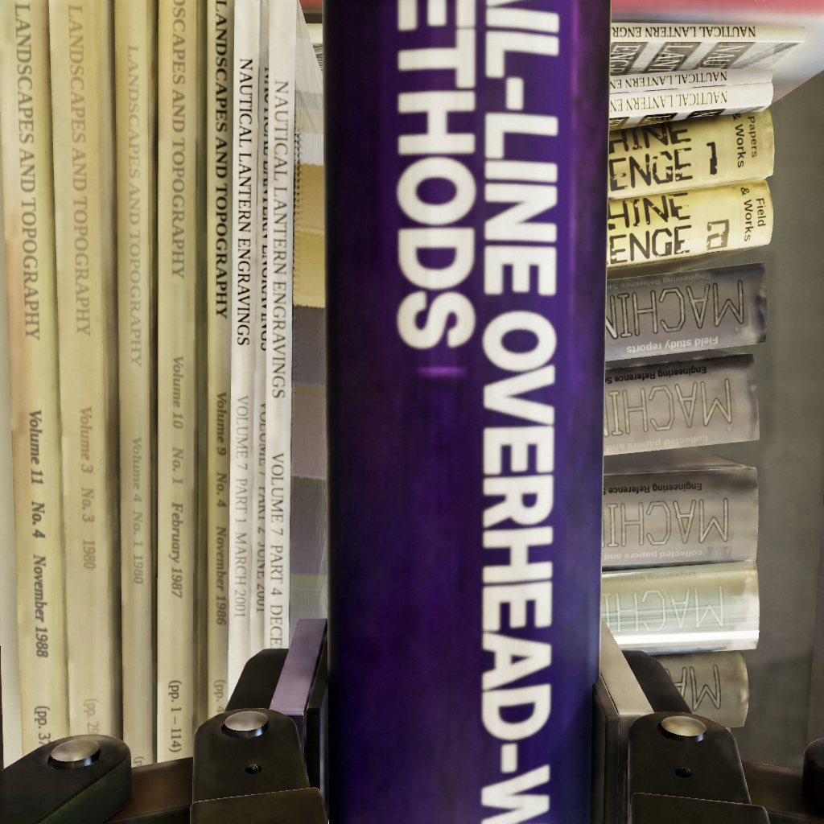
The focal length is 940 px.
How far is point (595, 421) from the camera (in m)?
0.123
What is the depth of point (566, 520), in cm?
12.1
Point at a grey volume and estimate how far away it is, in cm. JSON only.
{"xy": [643, 305], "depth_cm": 41.0}
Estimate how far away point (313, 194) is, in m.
0.267
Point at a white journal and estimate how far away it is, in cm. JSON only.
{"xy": [244, 300], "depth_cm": 23.5}
